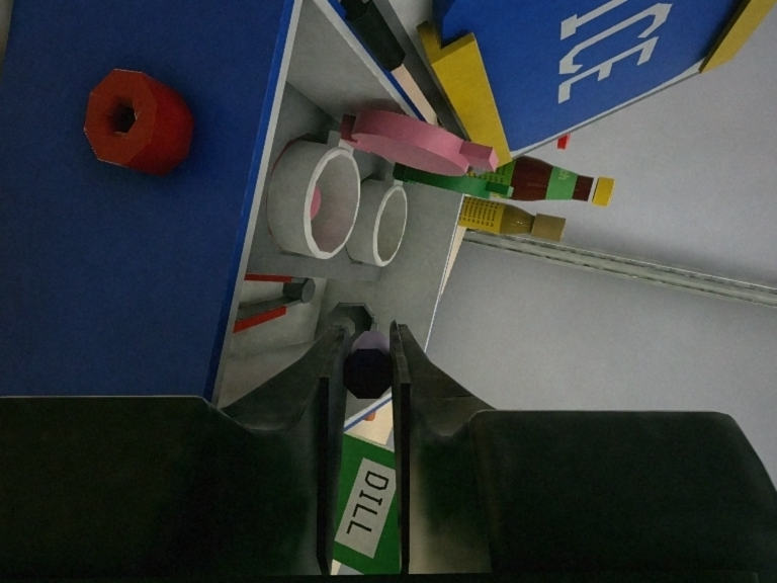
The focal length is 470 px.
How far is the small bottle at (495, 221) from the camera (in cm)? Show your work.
True size ≈ 4.0 cm
Edge pixels: (493, 233), (500, 202)
Size in pixels = √((500 - 493)² + (233 - 202)²) = 32 px
Depth = focal length × true size / size in pixels = 470 × 4.0 / 32 = 58.8 cm
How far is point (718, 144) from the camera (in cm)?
54.9
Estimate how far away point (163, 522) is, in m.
0.031
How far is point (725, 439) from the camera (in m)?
0.035
